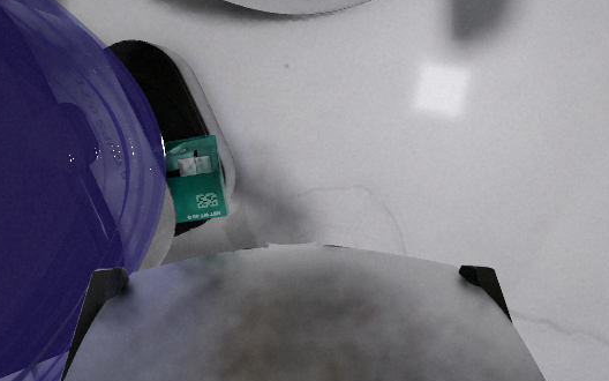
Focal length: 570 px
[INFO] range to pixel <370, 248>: 45.3 cm.
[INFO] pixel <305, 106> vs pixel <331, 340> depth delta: 36.3 cm.
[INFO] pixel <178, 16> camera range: 43.3 cm.
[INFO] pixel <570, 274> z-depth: 44.5 cm.
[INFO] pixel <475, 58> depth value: 42.3 cm.
